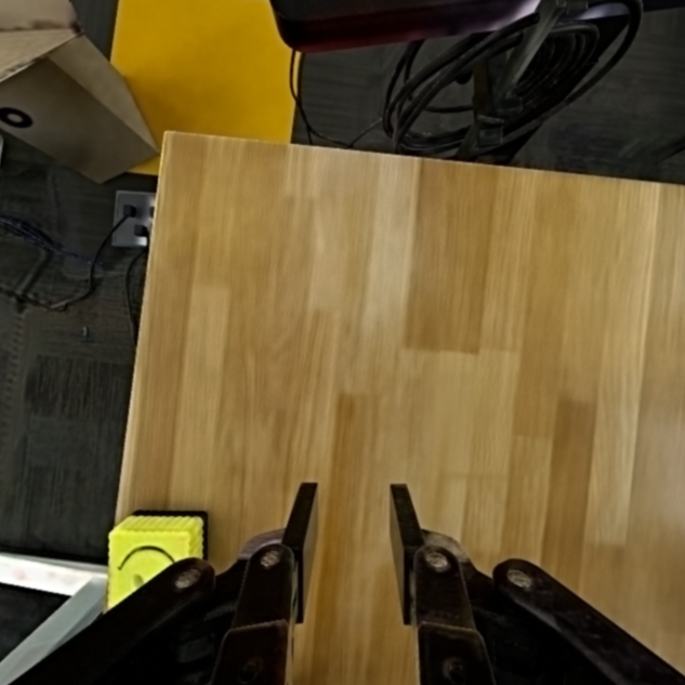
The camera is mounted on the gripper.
1. Tell me the distance from the viewpoint to the spot at [609, 90]. Tell me briefly.
From where the picture was taken, the spot at [609, 90] is about 0.843 metres away.
2. The spot at [543, 254] is how far from the camera? Tell me briefly.
The depth of the spot at [543, 254] is 0.191 metres.
3. distance from the spot at [190, 487] to the spot at [543, 254]? Tell me briefly.
Measured point to point, the spot at [190, 487] and the spot at [543, 254] are 0.285 metres apart.
